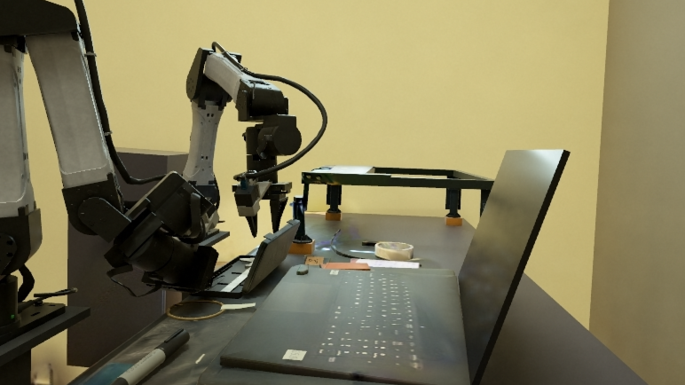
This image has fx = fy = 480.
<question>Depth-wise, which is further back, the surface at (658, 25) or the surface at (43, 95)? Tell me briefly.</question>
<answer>The more distant is the surface at (658, 25).</answer>
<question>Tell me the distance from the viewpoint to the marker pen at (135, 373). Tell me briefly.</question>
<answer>It's 19.7 in away.</answer>
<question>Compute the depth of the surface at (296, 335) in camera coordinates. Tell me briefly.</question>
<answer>Estimated at 21.8 in.</answer>
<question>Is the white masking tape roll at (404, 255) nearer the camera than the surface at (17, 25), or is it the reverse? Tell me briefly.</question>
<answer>It's the surface at (17, 25).</answer>
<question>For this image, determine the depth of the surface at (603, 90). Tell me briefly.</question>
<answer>Estimated at 66.4 in.</answer>
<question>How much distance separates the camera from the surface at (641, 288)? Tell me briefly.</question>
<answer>It's roughly 55.9 in from the lens.</answer>
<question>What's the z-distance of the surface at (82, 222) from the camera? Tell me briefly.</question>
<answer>Around 23.3 in.</answer>
